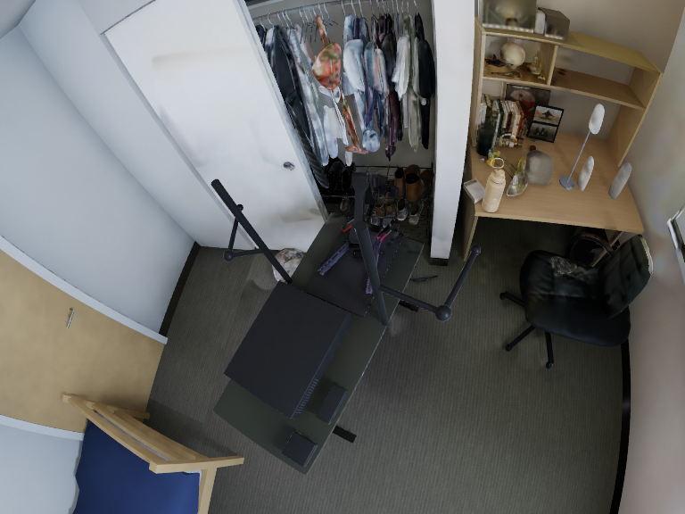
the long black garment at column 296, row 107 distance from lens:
4.5 ft
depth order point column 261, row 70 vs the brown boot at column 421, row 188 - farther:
the brown boot at column 421, row 188
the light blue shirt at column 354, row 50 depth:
3.8 ft
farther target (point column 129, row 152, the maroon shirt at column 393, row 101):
point column 129, row 152
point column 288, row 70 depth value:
4.9 ft
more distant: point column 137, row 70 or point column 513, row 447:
point column 513, row 447
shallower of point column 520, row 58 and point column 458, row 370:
point column 520, row 58
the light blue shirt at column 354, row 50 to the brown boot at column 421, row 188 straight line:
3.0 ft
